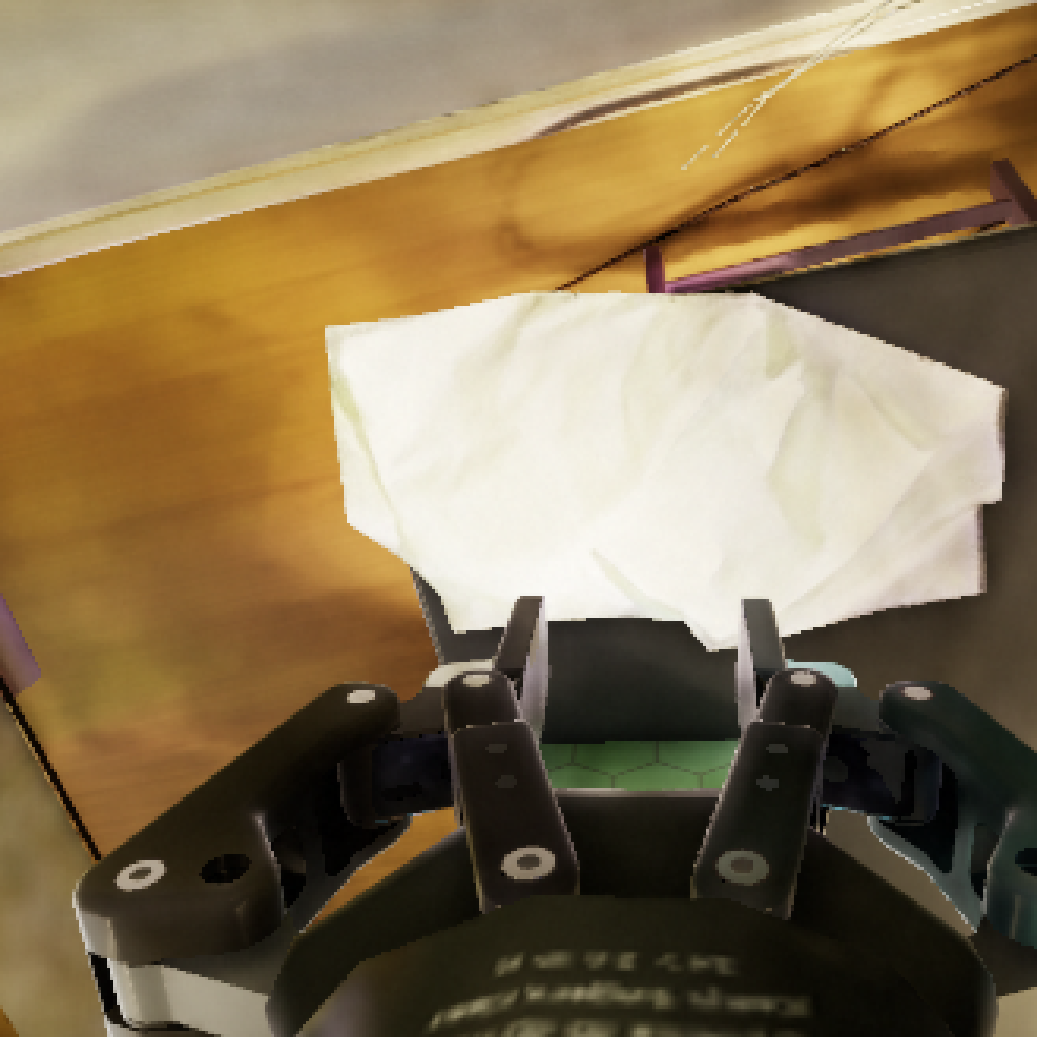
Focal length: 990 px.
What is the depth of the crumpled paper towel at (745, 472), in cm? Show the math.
Actual size ≈ 20.6 cm
Endpoints: (340, 472), (1001, 472)
Apparent size = 1001 - 340 = 661 px
Depth = focal length * actual size / apparent size = 990 * 20.6 / 661 = 30.9 cm
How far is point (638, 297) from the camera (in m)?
0.28
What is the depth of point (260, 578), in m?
1.04
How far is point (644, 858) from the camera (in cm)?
12.8
